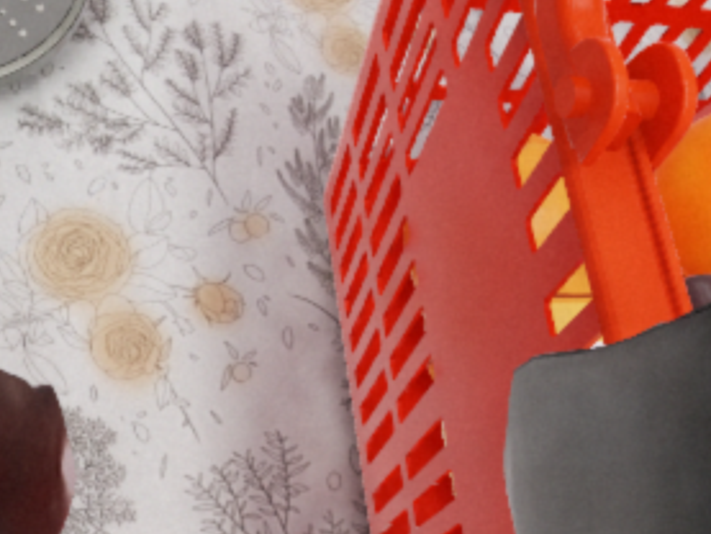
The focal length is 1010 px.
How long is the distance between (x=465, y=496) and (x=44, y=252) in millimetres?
203

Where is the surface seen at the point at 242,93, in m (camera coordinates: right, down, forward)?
(-0.049, -0.076, 0.443)

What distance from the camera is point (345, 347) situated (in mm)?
392

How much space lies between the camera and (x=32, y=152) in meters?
0.40

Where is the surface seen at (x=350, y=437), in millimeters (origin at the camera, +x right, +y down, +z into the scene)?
(-2, 66, 391)

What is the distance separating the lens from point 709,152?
1.240 feet

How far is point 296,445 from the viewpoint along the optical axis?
383mm

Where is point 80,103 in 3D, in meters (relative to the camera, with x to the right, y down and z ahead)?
(-0.113, -0.067, 0.418)

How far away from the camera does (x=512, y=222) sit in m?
0.23

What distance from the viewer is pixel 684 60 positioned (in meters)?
0.16

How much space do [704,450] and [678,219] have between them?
35.9cm

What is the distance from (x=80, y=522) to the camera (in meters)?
0.35

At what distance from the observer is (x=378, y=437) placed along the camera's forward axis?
38.5cm

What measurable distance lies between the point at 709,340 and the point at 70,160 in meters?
0.39

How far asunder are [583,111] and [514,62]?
6.0 centimetres

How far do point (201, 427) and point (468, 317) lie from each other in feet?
0.51

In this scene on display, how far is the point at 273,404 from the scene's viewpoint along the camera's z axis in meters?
0.39

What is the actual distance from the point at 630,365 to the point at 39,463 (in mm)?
54
